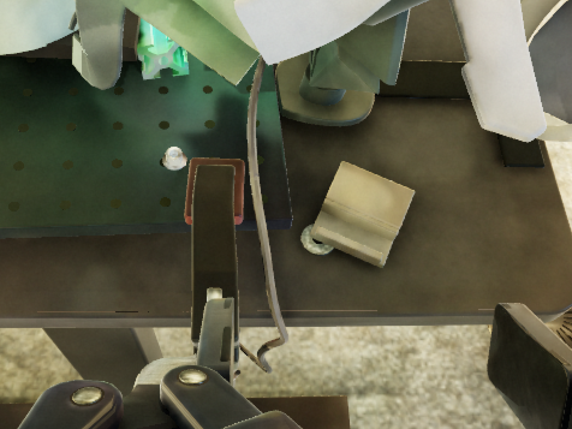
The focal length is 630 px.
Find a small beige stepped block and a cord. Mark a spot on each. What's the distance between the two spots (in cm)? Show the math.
Small beige stepped block: at (356, 203), depth ≈ 34.0 cm
Cord: at (267, 368), depth ≈ 41.7 cm
Gap across the image ≈ 11.8 cm
Depth gap = 41.7 - 34.0 = 7.7 cm
Distance = √(gap across the image² + depth gap²) = √(11.8² + 7.7²) = 14.1 cm
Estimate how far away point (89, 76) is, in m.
0.303
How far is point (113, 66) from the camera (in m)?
0.287
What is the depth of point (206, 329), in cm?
13.9
